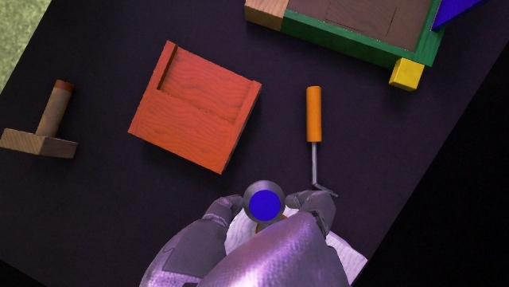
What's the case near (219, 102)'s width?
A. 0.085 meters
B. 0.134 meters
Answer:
B.
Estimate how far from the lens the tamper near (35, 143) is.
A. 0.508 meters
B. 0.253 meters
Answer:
B.
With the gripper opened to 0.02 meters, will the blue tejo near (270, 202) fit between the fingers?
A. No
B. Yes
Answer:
A.
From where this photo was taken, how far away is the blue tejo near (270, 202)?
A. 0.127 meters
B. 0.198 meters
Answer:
B.
